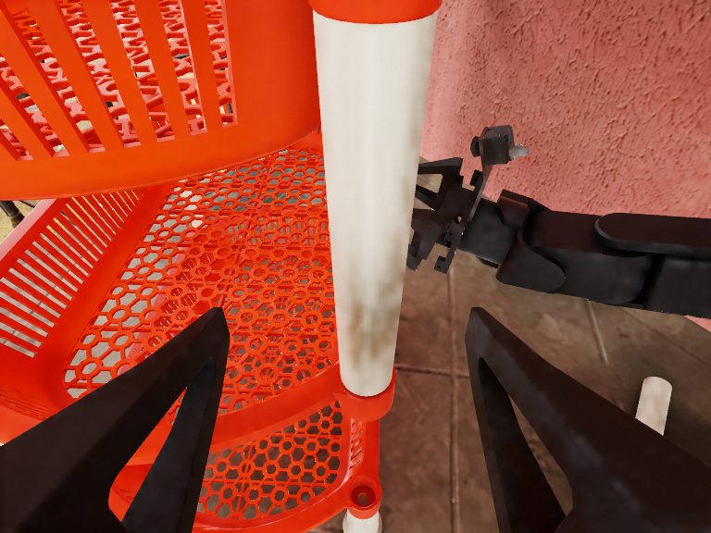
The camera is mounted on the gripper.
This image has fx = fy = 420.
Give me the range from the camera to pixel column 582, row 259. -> roughly 36.7 cm
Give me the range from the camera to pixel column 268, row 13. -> roughly 8.5 cm
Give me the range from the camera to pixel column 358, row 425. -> roughly 34.8 cm
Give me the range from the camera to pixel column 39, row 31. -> roughly 19.1 cm
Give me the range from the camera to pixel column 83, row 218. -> roughly 28.5 cm
